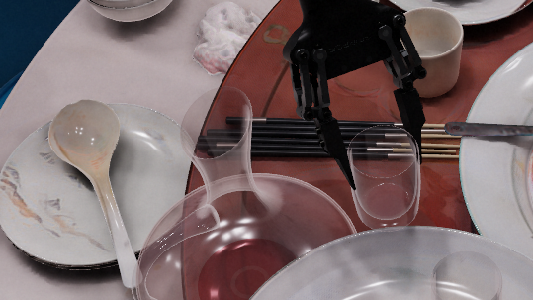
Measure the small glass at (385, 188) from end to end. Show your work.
Real size ≈ 8.4 cm
Edges: (381, 124), (388, 231)
Size in the image = √((388 - 381)² + (231 - 124)²) = 107 px
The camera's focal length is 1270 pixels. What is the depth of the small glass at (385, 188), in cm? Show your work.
Depth = focal length · real size / size in the image = 1270 · 8.4 / 107 = 99.7 cm
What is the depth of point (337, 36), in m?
0.93
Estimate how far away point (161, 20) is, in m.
1.49
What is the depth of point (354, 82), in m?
1.33
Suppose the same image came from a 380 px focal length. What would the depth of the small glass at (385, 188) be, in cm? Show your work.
Depth = focal length · real size / size in the image = 380 · 8.4 / 107 = 29.8 cm
